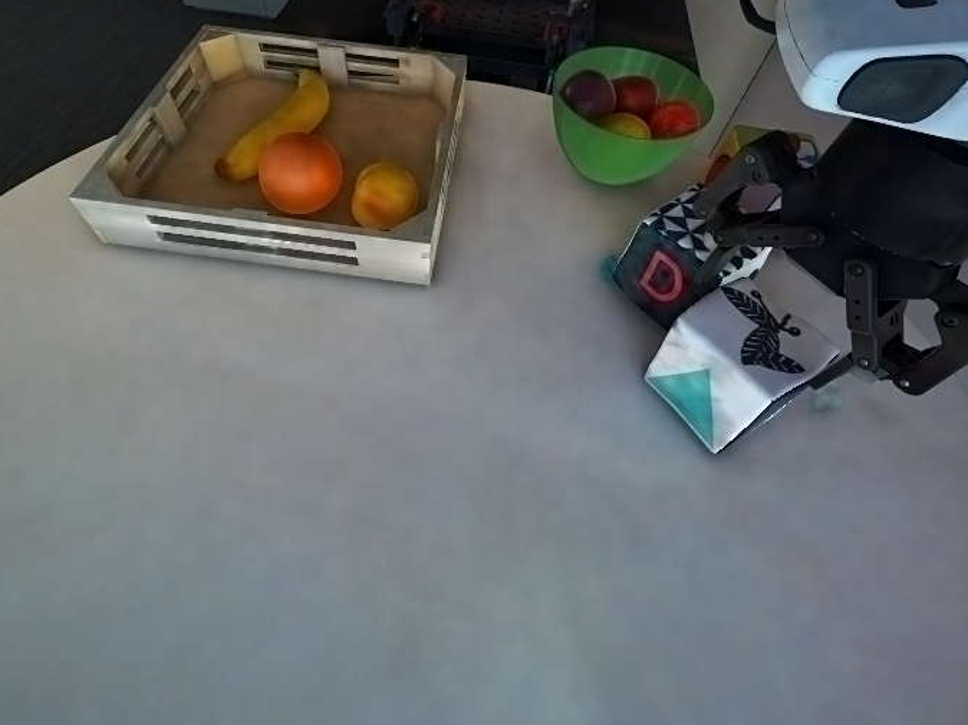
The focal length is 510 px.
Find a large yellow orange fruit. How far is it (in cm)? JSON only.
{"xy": [388, 194], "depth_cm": 43.7}
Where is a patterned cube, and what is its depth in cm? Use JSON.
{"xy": [747, 373], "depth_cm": 32.2}
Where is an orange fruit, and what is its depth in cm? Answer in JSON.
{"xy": [295, 158], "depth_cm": 43.1}
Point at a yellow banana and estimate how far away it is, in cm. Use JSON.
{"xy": [316, 96], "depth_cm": 53.8}
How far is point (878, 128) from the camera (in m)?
0.205
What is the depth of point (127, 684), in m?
0.285
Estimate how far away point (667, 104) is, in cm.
47.7
